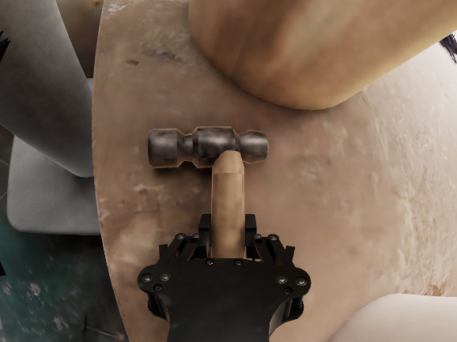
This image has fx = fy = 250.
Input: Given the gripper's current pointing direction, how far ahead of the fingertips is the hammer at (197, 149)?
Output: 1.5 centimeters
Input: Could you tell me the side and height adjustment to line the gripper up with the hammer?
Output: 2.2 centimeters left, 5.4 centimeters up
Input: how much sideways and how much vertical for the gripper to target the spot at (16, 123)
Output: 29.8 centimeters left, 7.5 centimeters up
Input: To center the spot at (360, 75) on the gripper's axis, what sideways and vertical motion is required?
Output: 10.7 centimeters right, 11.1 centimeters up
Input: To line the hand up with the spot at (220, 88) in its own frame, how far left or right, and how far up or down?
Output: 1.0 centimeters left, 9.1 centimeters up
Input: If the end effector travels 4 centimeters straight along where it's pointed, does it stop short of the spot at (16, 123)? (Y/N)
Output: Y
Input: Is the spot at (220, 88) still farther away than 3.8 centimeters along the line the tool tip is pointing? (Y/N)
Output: Y
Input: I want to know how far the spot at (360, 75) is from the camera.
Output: 17.5 centimeters
